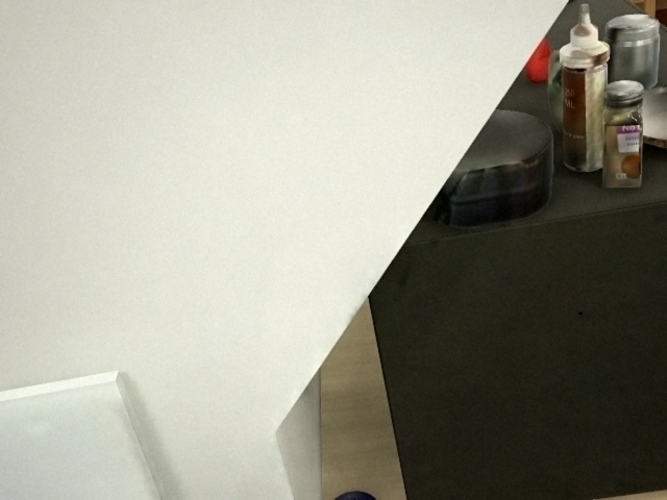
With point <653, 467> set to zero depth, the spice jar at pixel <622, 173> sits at -176 mm.
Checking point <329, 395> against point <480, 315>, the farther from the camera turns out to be point <329, 395>.
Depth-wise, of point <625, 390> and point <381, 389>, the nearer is point <625, 390>.
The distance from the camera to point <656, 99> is 816 mm.
